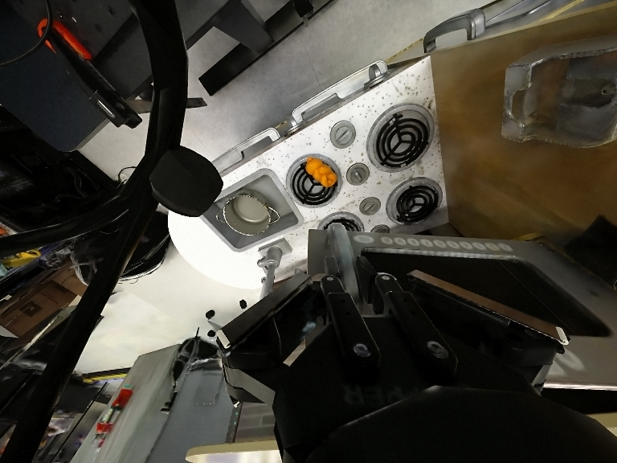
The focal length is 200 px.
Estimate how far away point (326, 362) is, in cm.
6.9
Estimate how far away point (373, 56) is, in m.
0.763
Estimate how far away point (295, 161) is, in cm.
44.3
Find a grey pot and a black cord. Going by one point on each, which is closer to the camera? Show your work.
Grey pot: pixel (242, 219), depth ≈ 61.3 cm
Black cord: pixel (21, 56), depth ≈ 20.4 cm
Depths: 20.4 < 61.3
Answer: black cord
